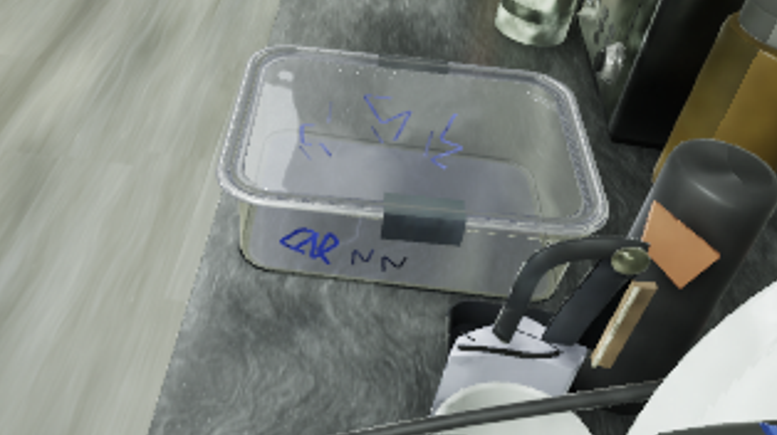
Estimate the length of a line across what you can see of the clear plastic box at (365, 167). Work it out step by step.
Physical size ≈ 26.7 cm
Endpoints: (220, 150), (605, 196)
Apparent size = sqrt((605 - 220)^2 + (196 - 150)^2) = 388 px
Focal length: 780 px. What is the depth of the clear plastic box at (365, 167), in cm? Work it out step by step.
Distance = focal length * physical size / apparent size = 780 * 26.7 / 388 = 53.7 cm
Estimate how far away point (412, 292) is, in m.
0.567
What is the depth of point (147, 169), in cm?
198.6
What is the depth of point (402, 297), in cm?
56.1
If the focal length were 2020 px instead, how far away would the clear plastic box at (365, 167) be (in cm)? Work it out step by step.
Distance = focal length * physical size / apparent size = 2020 * 26.7 / 388 = 139.0 cm
